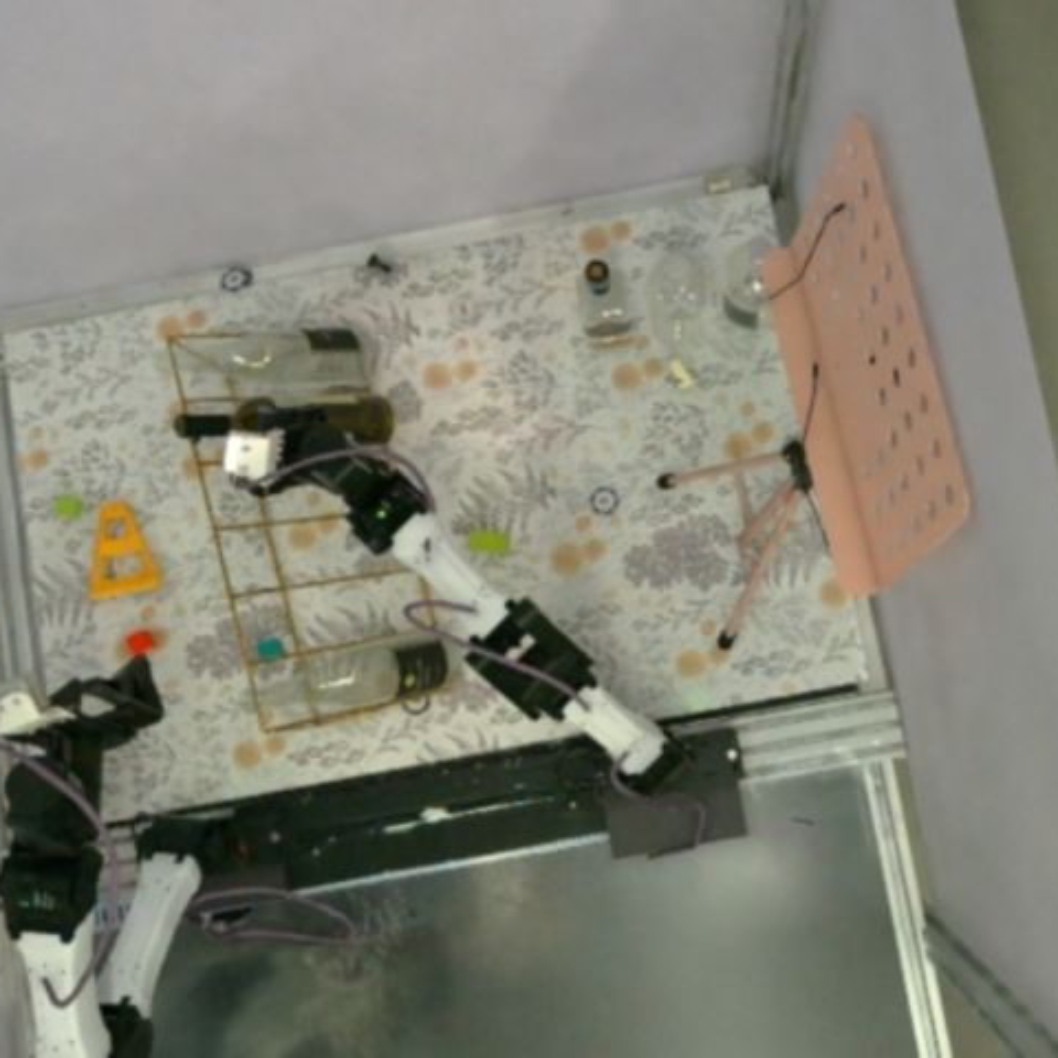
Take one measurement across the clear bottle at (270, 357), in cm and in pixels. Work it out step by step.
True size ≈ 29.9 cm
Opposite edges: (152, 357), (376, 357)
Size in the image = 376 - 152 = 224 px
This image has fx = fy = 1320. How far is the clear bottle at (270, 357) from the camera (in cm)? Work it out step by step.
Distance = focal length · true size / size in the image = 1320 · 29.9 / 224 = 176.2 cm
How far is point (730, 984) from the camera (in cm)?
172.1
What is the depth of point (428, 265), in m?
1.862
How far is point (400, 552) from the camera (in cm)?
145.2
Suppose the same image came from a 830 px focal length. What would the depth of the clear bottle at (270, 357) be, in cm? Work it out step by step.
Distance = focal length · true size / size in the image = 830 · 29.9 / 224 = 110.8 cm
